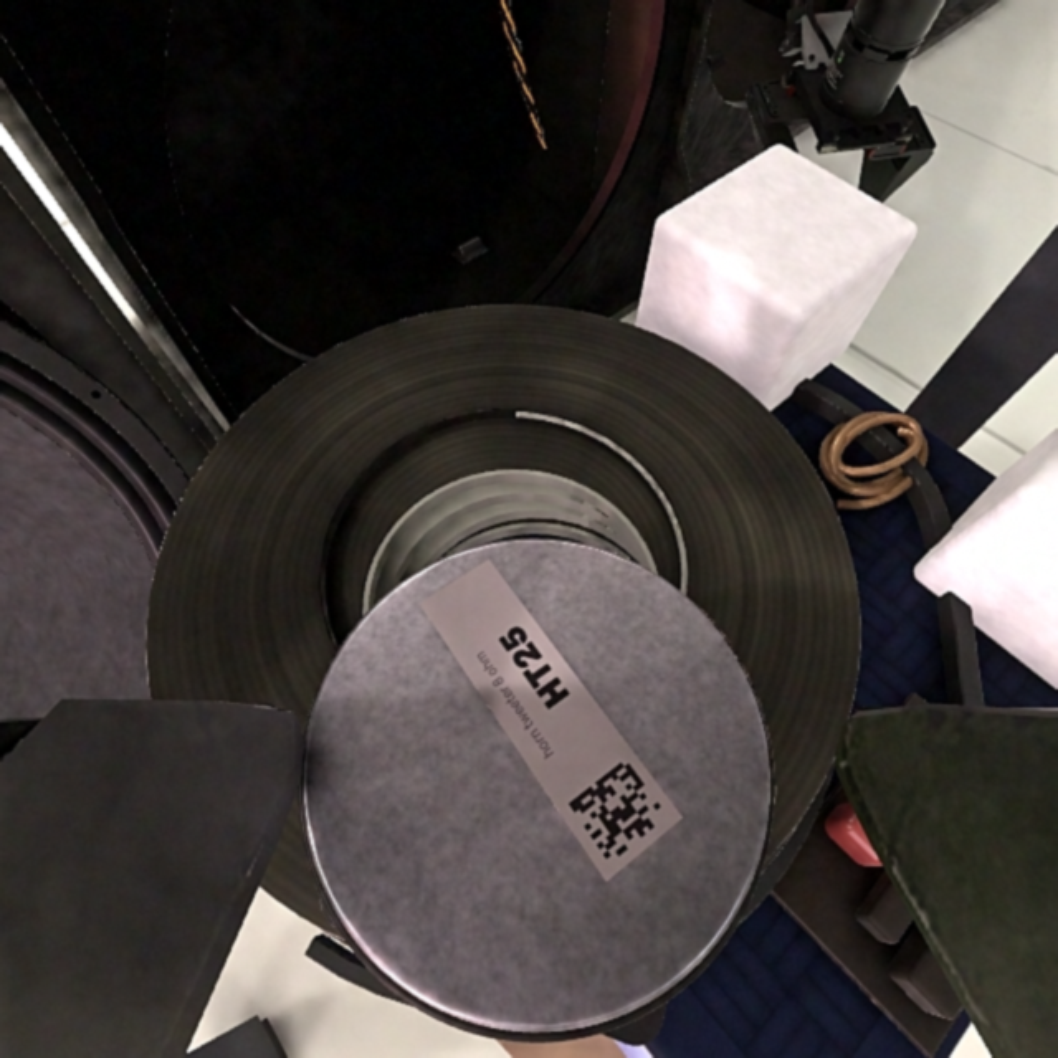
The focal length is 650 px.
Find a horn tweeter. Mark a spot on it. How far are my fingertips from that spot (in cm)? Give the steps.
Where the fingertips would meet: at (565, 701), depth ≈ 10.1 cm
Horn tweeter: at (567, 815), depth ≈ 10.1 cm
Forward = object depth − fingertip depth = 10.1 − 10.1 = 0.0 cm
Right of the fingertips ≈ 0.0 cm
Down from the fingertips ≈ 1.8 cm
Total distance = √(forward² + right² + down²) = √(0.0² + 0.0² + 1.8²) = 1.8 cm
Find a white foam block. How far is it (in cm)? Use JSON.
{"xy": [772, 281], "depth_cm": 22.5}
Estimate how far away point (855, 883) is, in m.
0.196
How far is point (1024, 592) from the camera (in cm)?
21.0
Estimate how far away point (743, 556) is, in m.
0.216
